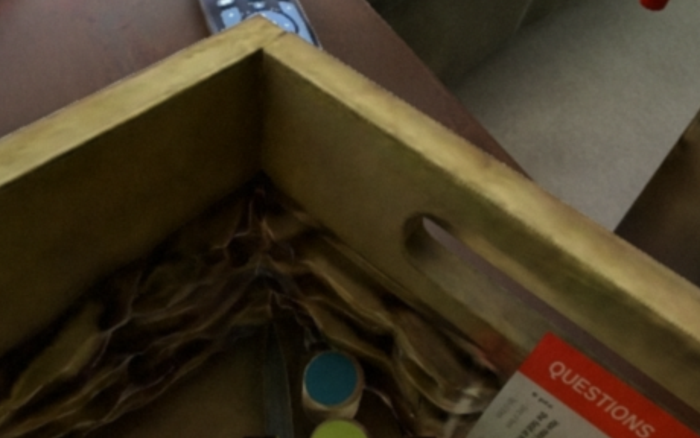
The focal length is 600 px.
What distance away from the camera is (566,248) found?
0.350ft

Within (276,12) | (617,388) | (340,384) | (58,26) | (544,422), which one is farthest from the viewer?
(58,26)

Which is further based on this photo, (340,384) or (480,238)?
(340,384)

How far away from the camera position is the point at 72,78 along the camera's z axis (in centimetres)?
29.0

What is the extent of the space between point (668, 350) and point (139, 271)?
11.5 centimetres

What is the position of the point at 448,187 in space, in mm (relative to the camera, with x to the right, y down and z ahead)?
(19, -6, 118)

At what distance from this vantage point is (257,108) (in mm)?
148

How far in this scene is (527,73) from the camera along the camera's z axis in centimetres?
122.3

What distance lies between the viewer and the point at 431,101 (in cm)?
30.4

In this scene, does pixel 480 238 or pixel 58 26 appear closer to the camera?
pixel 480 238

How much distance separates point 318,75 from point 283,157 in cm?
3.1

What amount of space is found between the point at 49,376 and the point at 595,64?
132.2 cm

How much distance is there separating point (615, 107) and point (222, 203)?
3.903 ft

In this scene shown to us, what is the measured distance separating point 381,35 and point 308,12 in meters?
0.045

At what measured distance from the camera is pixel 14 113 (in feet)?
0.896

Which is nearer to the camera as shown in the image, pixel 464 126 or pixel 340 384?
pixel 340 384

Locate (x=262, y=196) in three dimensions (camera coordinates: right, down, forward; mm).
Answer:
(-26, -7, 176)

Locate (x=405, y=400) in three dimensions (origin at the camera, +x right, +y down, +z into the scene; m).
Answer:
(0.016, 0.053, 0.178)

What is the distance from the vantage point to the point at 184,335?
181mm

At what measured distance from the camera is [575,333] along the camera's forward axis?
9.13 inches

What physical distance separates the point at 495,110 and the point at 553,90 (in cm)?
14.9

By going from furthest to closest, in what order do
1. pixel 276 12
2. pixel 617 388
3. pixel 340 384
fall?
pixel 276 12
pixel 340 384
pixel 617 388

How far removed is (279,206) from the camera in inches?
6.77
